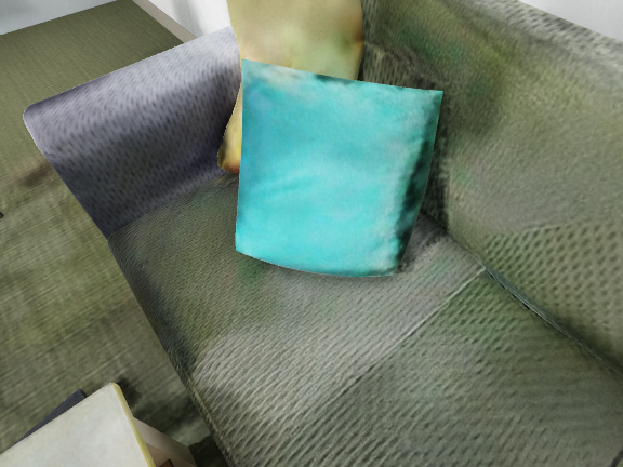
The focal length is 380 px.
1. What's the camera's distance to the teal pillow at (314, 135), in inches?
21.0 in.
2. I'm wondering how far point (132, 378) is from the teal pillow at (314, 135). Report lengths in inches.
32.0 in.
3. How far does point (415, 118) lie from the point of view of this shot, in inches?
22.7 in.
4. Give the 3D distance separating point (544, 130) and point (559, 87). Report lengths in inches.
2.1 in.
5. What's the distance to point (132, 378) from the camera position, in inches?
37.5 in.
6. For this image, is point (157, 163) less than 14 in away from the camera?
No.
